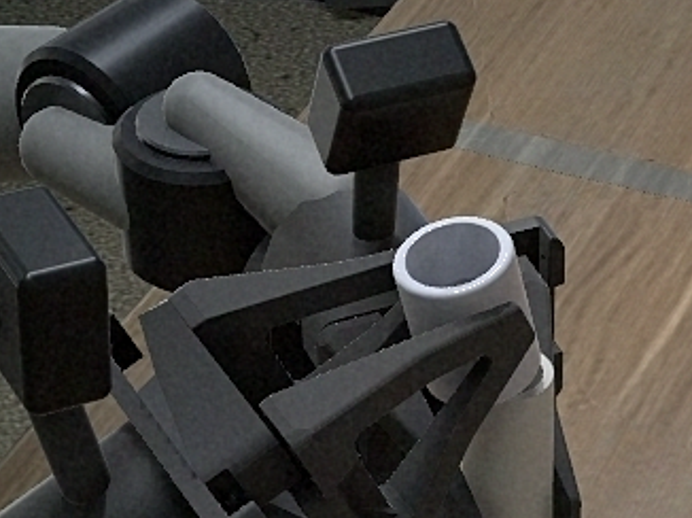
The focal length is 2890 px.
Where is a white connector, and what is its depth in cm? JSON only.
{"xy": [442, 277], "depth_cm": 79.8}
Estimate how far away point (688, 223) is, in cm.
129.1
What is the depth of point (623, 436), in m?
1.173
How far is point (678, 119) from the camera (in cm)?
135.8
